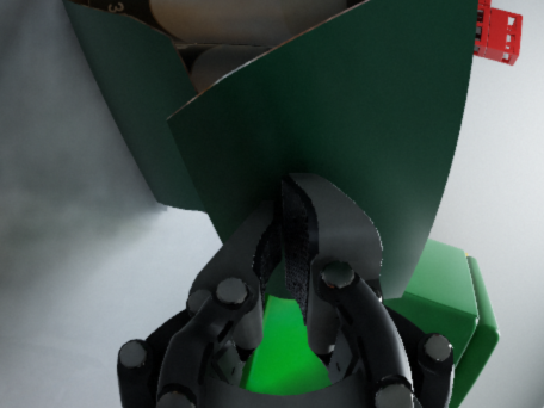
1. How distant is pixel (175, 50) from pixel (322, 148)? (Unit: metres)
approx. 0.065 m
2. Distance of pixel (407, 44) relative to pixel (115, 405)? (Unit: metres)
approx. 0.345 m
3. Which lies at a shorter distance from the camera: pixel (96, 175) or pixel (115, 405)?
pixel (96, 175)
